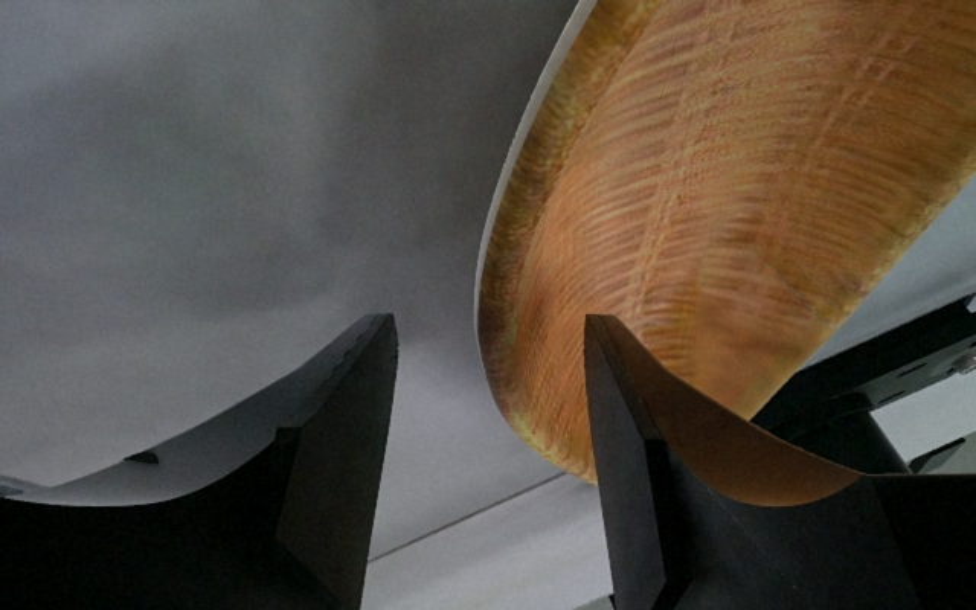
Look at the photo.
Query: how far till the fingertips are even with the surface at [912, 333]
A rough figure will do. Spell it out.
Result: ten centimetres
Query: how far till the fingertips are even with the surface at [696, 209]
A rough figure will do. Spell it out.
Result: four centimetres
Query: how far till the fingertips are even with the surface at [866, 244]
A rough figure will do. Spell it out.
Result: three centimetres
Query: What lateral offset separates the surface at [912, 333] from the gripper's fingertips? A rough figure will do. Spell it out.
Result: right twenty-one centimetres
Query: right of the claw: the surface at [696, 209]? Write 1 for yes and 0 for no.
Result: 1
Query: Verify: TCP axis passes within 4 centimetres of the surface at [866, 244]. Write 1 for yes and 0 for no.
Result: 0
